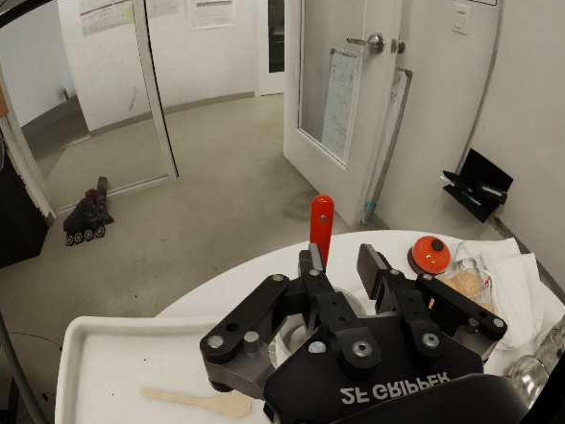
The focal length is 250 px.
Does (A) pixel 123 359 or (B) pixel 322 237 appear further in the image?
(A) pixel 123 359

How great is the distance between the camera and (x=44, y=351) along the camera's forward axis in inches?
28.17

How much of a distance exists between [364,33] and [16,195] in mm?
2191

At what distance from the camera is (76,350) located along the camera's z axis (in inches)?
8.41

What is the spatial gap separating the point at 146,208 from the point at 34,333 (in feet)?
3.681

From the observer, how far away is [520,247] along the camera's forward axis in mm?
590

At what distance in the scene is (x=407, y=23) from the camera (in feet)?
2.454

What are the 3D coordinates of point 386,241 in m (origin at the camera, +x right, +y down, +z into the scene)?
(0.174, 0.050, 0.392)

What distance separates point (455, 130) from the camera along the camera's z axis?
765 millimetres

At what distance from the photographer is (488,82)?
548mm

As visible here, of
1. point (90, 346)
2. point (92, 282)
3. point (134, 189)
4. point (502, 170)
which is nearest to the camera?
point (90, 346)

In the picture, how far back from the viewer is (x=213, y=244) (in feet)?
4.321

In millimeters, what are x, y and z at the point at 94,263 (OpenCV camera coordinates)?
(-1104, 308, 1164)

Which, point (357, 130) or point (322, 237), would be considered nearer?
point (322, 237)

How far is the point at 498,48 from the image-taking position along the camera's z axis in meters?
0.465

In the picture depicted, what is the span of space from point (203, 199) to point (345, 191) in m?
0.906

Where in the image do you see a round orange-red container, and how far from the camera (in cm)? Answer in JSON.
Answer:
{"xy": [420, 258], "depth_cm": 33.1}

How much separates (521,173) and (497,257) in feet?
1.687

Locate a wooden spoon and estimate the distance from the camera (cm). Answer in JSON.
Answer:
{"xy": [240, 410], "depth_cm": 20.4}
